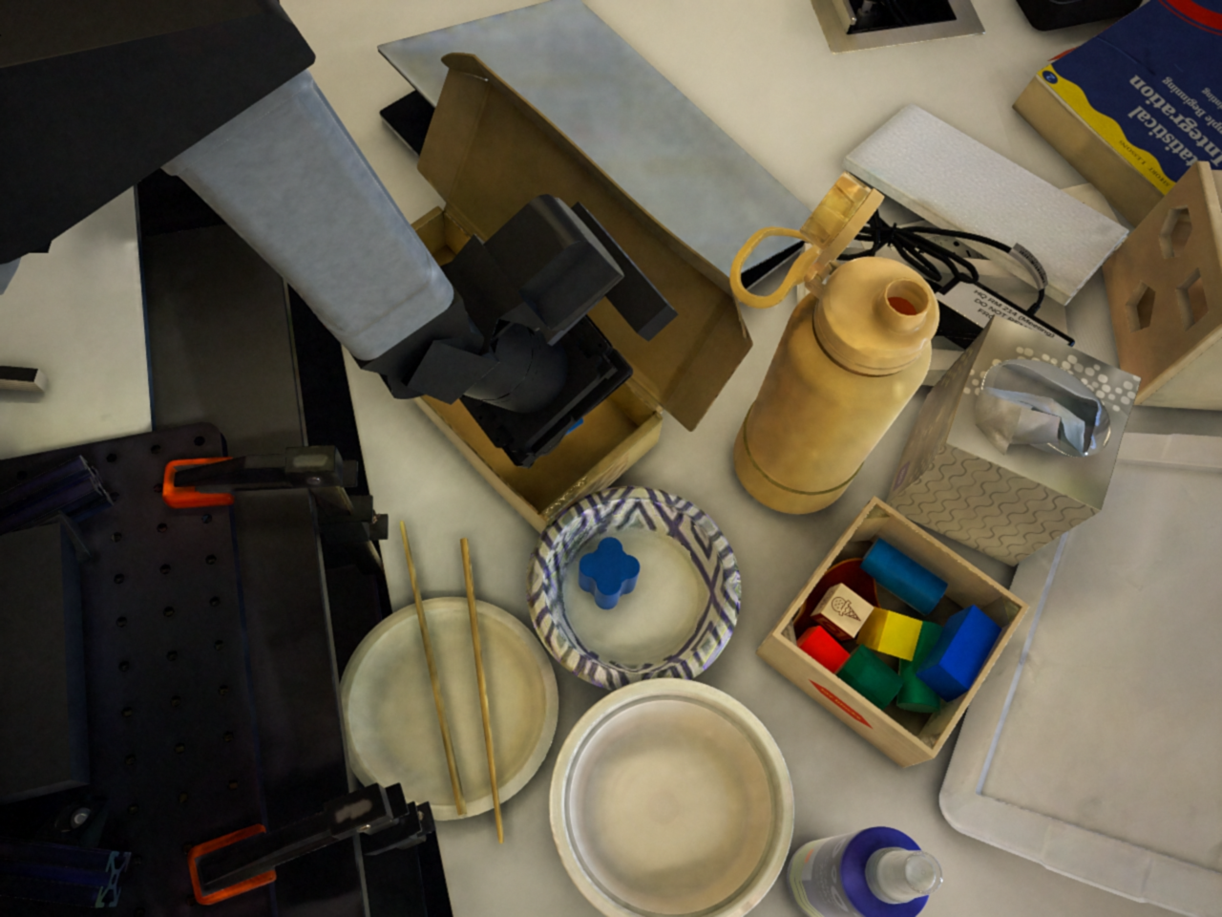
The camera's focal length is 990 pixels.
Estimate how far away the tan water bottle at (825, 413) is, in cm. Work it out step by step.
Real size ~ 8.6 cm
Edge pixels: (761, 384), (880, 438)
Size in the image = sqrt((880 - 761)**2 + (438 - 384)**2) = 131 px
Depth = focal length * real size / size in the image = 990 * 8.6 / 131 = 65.0 cm
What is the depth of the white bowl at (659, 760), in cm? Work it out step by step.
Real size ~ 15.5 cm
Edge pixels: (549, 797), (793, 797)
Size in the image = 793 - 549 = 244 px
Depth = focal length * real size / size in the image = 990 * 15.5 / 244 = 62.9 cm
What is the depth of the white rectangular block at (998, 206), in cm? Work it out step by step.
Real size ~ 22.7 cm
Edge pixels: (876, 130), (1097, 268)
Size in the image = sqrt((1097 - 876)**2 + (268 - 130)**2) = 261 px
Depth = focal length * real size / size in the image = 990 * 22.7 / 261 = 86.1 cm
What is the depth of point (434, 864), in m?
1.347
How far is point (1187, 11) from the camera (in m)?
0.941
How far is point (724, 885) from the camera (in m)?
0.635
